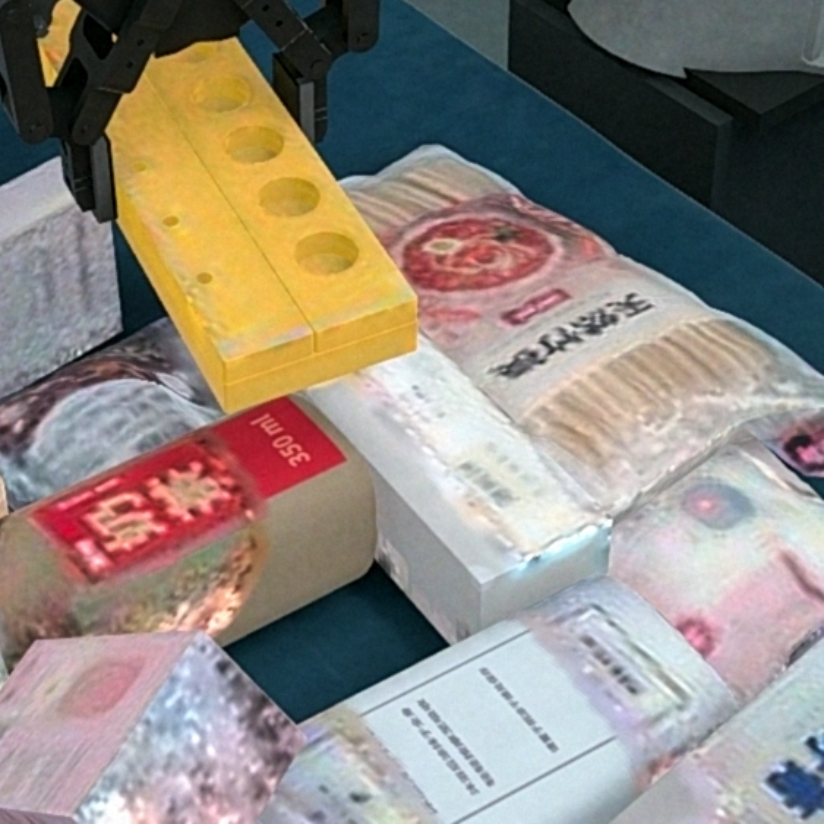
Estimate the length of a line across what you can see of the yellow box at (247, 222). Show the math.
Actual size ≈ 7.3 cm
Opposite edges: (149, 278), (332, 175)
Size in pixels = √((332 - 149)² + (278 - 175)²) = 210 px
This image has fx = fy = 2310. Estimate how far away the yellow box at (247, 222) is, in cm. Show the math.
Distance = focal length · actual size / size in pixels = 2310 · 7.3 / 210 = 80.3 cm
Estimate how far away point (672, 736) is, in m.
0.72
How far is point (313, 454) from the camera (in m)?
0.78
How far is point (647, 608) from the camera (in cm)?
75.6
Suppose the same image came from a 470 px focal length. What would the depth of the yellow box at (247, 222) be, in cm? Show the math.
Distance = focal length · actual size / size in pixels = 470 · 7.3 / 210 = 16.3 cm
